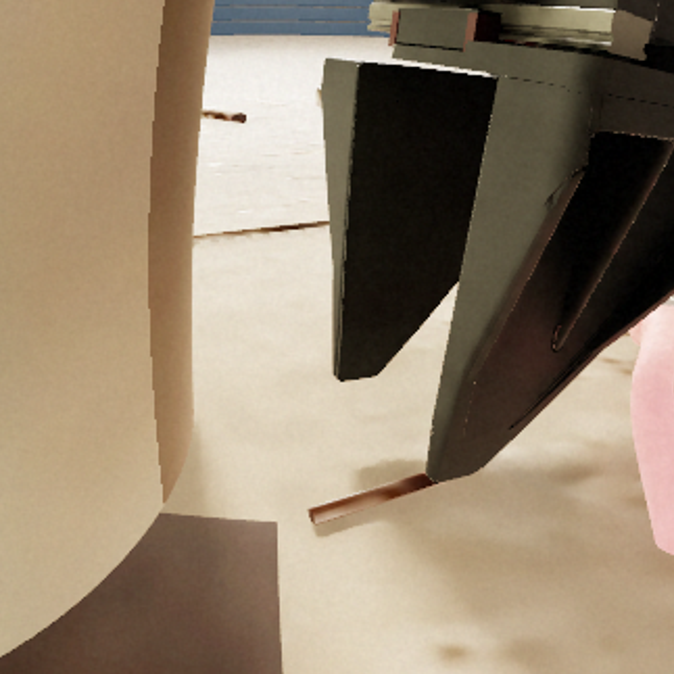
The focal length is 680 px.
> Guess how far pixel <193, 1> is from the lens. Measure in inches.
4.5 inches.
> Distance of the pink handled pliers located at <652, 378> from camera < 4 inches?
No.
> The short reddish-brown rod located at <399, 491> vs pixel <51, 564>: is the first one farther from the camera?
Yes.
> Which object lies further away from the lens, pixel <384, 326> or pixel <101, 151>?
Pixel <384, 326>.
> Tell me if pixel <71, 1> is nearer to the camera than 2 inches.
No.
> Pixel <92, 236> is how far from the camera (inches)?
4.1 inches.
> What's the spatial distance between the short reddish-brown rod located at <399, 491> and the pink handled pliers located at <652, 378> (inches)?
3.1 inches.
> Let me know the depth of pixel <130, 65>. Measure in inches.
3.9 inches.
